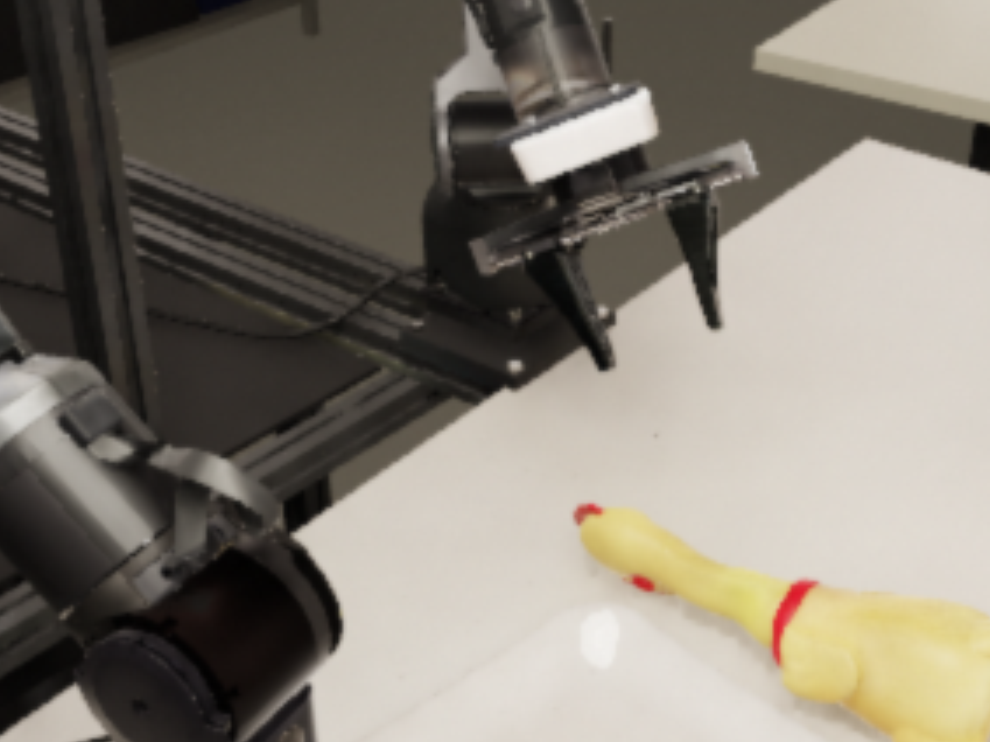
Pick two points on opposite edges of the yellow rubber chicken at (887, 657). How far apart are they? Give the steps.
True span ≈ 7.0 cm
Edge pixels: (854, 713), (923, 598)
Span in pixels = sqrt((923 - 854)^2 + (713 - 598)^2) = 134 px
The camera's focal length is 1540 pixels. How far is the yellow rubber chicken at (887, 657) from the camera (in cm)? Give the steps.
Distance = focal length * true span / span in pixels = 1540 * 7.0 / 134 = 80.4 cm
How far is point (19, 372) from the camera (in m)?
0.468
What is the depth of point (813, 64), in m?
1.706
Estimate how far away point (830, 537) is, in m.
0.978
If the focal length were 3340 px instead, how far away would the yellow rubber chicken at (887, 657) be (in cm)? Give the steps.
Distance = focal length * true span / span in pixels = 3340 * 7.0 / 134 = 174.5 cm
